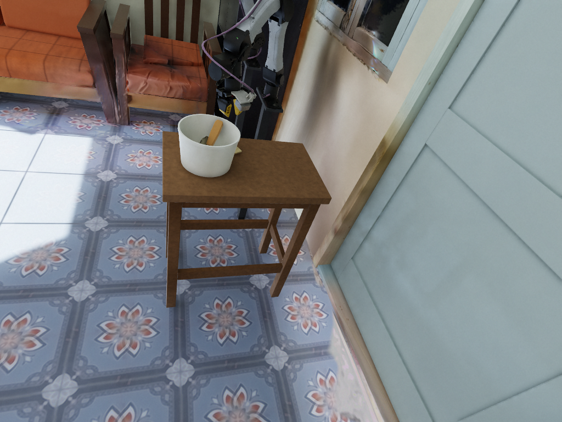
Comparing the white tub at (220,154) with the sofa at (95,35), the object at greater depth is the sofa.
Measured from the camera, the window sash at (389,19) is one hundred thirty-five centimetres away.
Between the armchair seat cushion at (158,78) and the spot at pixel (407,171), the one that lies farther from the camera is the armchair seat cushion at (158,78).
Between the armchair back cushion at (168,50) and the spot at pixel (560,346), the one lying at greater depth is the armchair back cushion at (168,50).
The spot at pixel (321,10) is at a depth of one hundred ninety centimetres.
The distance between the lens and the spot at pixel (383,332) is one hundred thirty-nine centimetres.
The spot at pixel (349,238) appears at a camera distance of one hundred sixty-five centimetres.
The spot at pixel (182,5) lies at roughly two hundred forty-four centimetres from the camera.
